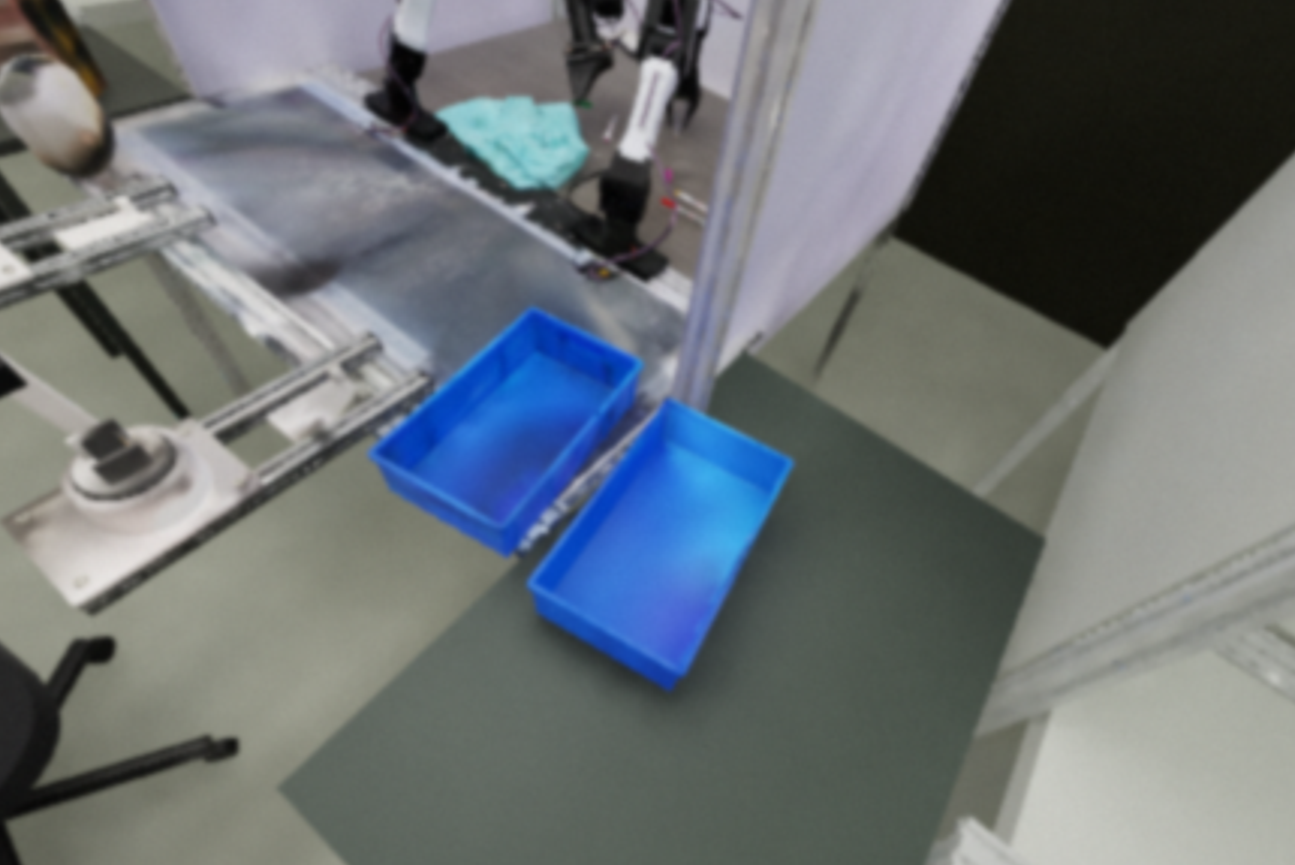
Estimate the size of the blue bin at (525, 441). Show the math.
Real size ≈ 33.9 cm
Edges: (432, 515), (580, 330)
Size in the image = √((580 − 432)² + (515 − 330)²) = 237 px
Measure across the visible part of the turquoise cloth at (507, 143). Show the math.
Real size ≈ 25.8 cm
Edges: (460, 143), (584, 143)
Size in the image = 584 − 460 = 124 px
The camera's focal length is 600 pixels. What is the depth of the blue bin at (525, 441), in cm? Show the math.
Distance = focal length × real size ÷ size in the image = 600 × 33.9 ÷ 237 = 85.8 cm
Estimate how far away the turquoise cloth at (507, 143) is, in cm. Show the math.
Distance = focal length × real size ÷ size in the image = 600 × 25.8 ÷ 124 = 124.8 cm
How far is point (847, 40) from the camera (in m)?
0.698
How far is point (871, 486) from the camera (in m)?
0.917
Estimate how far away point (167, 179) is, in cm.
103.5
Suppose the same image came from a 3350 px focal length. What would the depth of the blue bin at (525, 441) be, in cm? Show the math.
Distance = focal length × real size ÷ size in the image = 3350 × 33.9 ÷ 237 = 479.2 cm
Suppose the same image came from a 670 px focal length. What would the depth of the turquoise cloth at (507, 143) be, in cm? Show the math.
Distance = focal length × real size ÷ size in the image = 670 × 25.8 ÷ 124 = 139.4 cm
